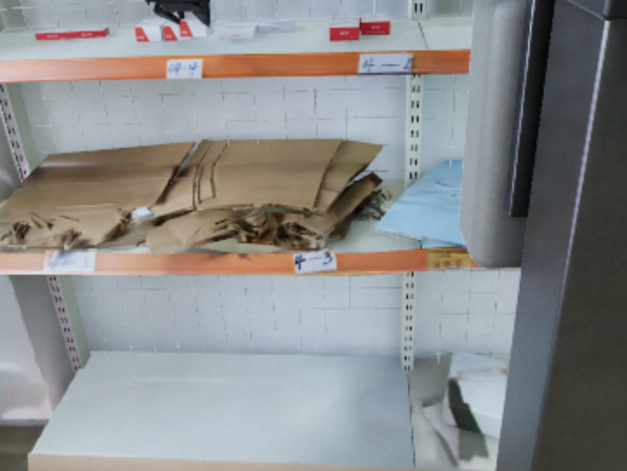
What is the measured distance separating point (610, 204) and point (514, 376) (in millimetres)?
253

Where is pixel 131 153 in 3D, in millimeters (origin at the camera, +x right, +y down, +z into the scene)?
(-412, -185, 1438)

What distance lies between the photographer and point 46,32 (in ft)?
4.12

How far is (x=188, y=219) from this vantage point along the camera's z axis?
1250 millimetres

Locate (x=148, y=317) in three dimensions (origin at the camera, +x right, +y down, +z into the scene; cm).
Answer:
(-44.7, 21.8, 174.4)

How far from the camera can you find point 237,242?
3.959 feet

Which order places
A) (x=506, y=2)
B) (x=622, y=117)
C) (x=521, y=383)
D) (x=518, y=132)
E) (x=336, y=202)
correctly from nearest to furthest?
(x=622, y=117) → (x=506, y=2) → (x=518, y=132) → (x=521, y=383) → (x=336, y=202)

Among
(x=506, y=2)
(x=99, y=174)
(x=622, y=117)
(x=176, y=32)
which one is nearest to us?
(x=622, y=117)

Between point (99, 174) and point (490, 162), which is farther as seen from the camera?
point (99, 174)

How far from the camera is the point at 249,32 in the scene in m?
1.18

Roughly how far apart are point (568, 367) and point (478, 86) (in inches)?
10.70

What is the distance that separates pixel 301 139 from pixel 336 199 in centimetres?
25.9

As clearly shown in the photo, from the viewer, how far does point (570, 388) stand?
1.939 ft

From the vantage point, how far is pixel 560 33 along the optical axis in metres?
0.50

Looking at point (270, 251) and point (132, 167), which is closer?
point (270, 251)

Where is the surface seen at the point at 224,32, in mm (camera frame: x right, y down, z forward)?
(-167, -381, 1185)

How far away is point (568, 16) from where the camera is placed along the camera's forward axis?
48.3 centimetres

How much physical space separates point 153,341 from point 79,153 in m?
0.59

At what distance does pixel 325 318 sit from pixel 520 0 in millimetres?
1248

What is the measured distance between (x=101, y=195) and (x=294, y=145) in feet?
1.41

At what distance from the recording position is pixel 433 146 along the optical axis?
1.43 m

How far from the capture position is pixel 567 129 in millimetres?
502

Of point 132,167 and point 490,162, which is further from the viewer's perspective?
point 132,167
